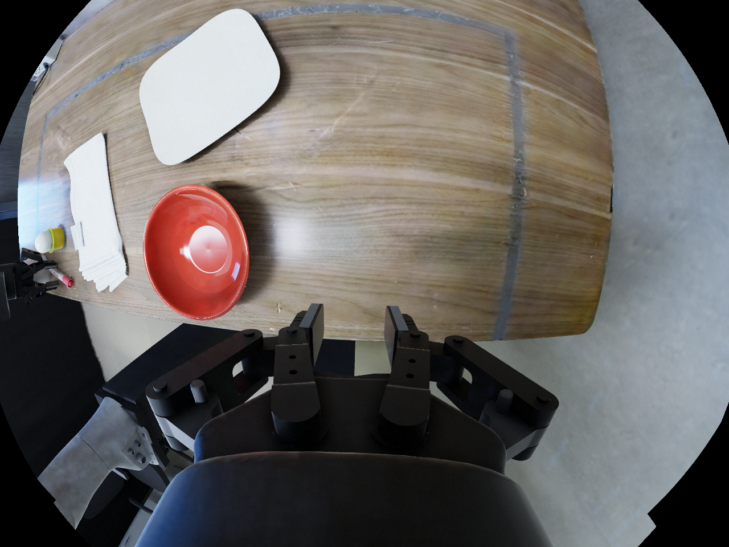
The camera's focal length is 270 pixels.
The camera sees the white cloth near column 90, row 182 at a depth of 27.8 centimetres.
From where the picture was taken, the white dish near column 207, row 109 is about 27.1 centimetres away.
The red bowl near column 189, row 221 appears at a camera distance of 30.1 centimetres.
From the viewpoint of this photo, the spot at pixel column 458, row 297 is 34.3 centimetres away.
When the spot at pixel column 651, row 194 and the spot at pixel column 371, row 404 are compared by distance to the camera, the closer is the spot at pixel column 371, row 404.
Comparing how far the spot at pixel column 322, row 141 and the spot at pixel column 392, row 297 are from the camera, the nearer is the spot at pixel column 322, row 141.
The depth at the spot at pixel column 135, row 236 is 31.2 centimetres.
